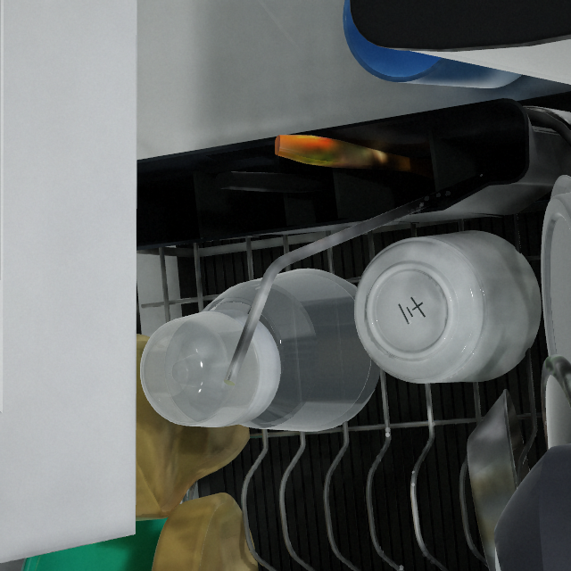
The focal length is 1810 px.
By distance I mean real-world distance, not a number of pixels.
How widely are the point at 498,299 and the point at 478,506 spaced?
11.1cm

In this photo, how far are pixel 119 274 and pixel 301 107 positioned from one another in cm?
42.0

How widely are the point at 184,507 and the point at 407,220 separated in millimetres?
203

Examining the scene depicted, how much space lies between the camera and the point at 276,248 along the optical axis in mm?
1169

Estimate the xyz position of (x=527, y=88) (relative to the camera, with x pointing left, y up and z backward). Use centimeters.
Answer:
(-14.5, 11.8, -108.3)

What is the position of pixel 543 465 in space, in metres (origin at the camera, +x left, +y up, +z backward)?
(-0.090, -0.063, -0.631)

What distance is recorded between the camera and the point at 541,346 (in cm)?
107.2

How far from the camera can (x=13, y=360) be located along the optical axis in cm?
71.1

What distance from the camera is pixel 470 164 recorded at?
98.4cm

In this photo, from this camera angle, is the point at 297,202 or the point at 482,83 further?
the point at 482,83

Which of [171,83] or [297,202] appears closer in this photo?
[297,202]

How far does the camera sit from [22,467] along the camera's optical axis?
0.716 metres

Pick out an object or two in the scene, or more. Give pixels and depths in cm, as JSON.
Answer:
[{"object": "metal straw", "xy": [263, 285], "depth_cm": 87.3}, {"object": "white cup", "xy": [440, 283], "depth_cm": 94.7}, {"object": "orange handled utensil", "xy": [314, 151], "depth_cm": 94.1}]

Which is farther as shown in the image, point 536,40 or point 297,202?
point 297,202

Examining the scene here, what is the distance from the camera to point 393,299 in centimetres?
96.4

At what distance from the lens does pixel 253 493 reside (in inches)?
46.44

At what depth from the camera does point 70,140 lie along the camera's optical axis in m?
0.740

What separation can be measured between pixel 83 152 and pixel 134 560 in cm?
41.3
